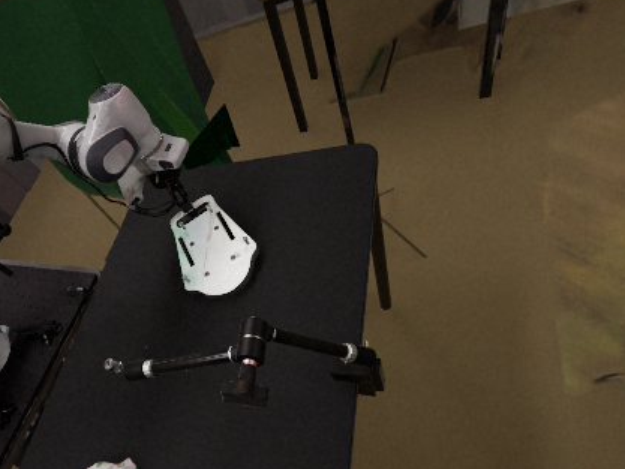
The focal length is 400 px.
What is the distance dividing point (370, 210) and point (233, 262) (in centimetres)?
31.1

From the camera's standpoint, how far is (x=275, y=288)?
0.843 metres

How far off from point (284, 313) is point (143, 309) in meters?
0.355

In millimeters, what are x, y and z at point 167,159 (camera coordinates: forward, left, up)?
(794, 292, 153)

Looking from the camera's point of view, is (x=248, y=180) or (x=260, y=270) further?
(x=248, y=180)

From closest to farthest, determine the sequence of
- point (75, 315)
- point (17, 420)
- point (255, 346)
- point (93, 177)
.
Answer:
1. point (255, 346)
2. point (93, 177)
3. point (17, 420)
4. point (75, 315)

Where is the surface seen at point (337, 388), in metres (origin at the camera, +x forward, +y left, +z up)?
(0.689, -0.045, -0.267)

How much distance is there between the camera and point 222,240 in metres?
0.909

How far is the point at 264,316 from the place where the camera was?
0.805 meters

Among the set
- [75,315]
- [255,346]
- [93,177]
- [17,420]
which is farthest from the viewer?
[75,315]

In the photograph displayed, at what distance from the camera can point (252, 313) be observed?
0.815 metres

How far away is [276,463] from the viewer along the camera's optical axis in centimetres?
62.6

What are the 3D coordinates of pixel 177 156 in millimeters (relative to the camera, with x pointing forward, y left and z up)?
(799, 271, 159)

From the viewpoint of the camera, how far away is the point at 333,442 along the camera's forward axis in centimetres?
63.5

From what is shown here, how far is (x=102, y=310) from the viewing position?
909 millimetres

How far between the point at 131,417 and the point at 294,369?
0.356 meters

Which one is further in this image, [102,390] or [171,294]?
[171,294]

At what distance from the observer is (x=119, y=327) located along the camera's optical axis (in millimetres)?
866

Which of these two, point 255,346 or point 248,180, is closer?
point 255,346

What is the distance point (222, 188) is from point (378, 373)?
641 mm

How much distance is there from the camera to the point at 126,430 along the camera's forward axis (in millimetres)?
702

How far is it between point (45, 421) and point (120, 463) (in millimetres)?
249

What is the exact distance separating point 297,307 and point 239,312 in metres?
0.126
